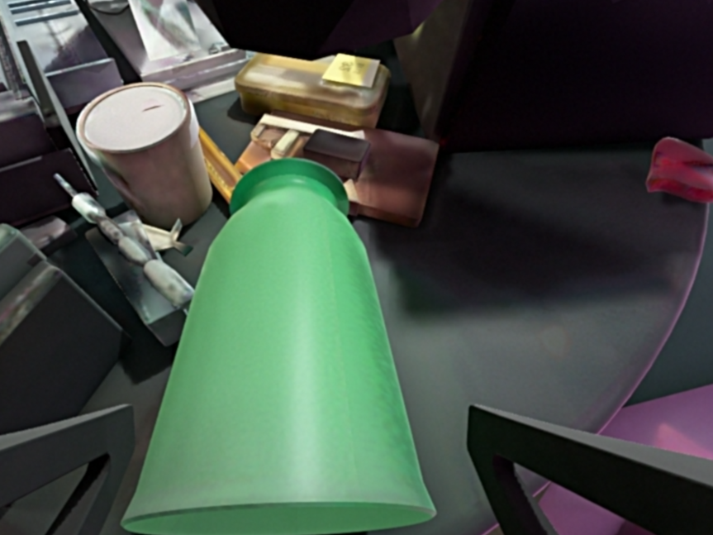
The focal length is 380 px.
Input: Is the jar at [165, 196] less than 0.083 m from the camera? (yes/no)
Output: no
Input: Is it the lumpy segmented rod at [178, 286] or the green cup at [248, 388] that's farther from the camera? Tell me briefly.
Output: It's the lumpy segmented rod.
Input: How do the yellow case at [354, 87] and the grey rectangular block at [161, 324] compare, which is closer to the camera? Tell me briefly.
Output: The grey rectangular block is closest.
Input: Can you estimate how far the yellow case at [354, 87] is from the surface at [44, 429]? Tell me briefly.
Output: I'd say 0.253 m.
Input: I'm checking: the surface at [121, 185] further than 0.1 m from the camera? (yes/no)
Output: yes
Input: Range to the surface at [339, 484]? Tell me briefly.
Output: It's 0.078 m away.
